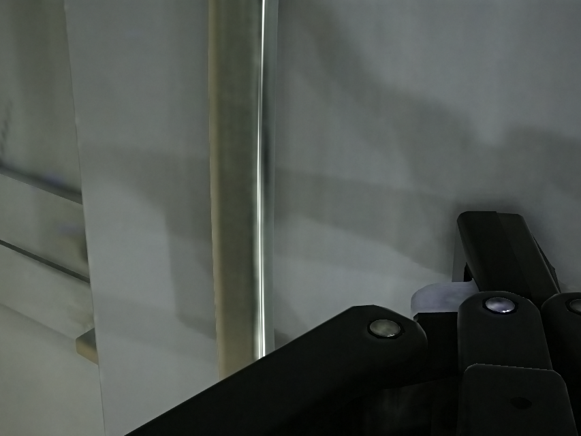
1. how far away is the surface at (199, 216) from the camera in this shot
9 inches.
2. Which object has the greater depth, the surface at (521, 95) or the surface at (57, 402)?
The surface at (57, 402).
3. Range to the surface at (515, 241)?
6 inches.
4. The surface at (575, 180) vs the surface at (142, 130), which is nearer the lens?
The surface at (575, 180).
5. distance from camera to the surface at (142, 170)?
9 inches.
